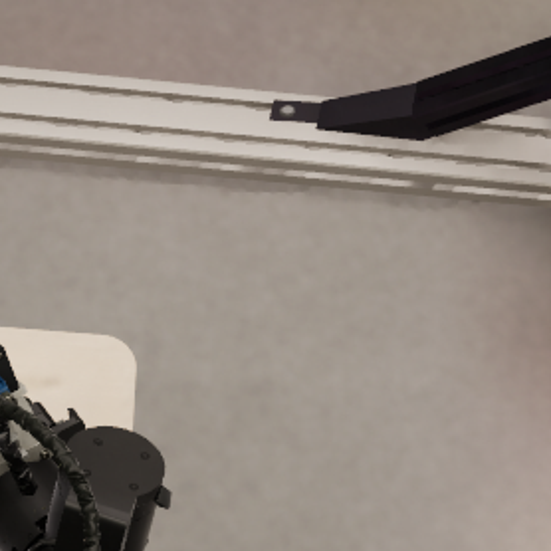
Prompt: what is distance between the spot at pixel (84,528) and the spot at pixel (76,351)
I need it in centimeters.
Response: About 70 cm, straight-line.

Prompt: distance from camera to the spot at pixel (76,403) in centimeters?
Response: 266 cm from the camera.

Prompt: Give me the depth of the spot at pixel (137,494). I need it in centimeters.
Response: Looks like 207 cm.

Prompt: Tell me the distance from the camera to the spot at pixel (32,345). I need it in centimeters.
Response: I'd say 267 cm.

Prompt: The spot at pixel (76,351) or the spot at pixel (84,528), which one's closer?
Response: Pretty sure it's the spot at pixel (84,528).

